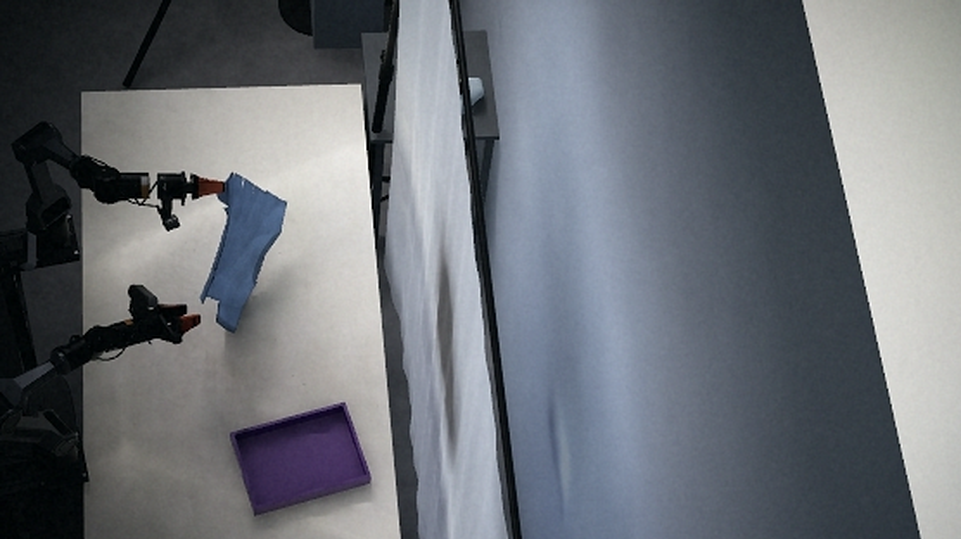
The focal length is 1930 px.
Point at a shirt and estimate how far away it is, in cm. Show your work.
Position in the image: (241, 270)
Opposite edges: (209, 297), (260, 188)
Apparent span = √((260 - 209)² + (297 - 188)²) = 120 px
Real span ≈ 27.9 cm
Distance = focal length · real span / apparent span = 1930 · 27.9 / 120 = 448.7 cm
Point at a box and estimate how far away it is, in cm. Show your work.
Position in the image: (301, 472)
Opposite edges: (242, 474), (359, 441)
Apparent span = √((359 - 242)² + (474 - 441)²) = 122 px
Real span ≈ 28.2 cm
Distance = focal length · real span / apparent span = 1930 · 28.2 / 122 = 446.1 cm
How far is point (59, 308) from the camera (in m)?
5.442
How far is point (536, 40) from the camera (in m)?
4.513
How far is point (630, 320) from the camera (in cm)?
358.3
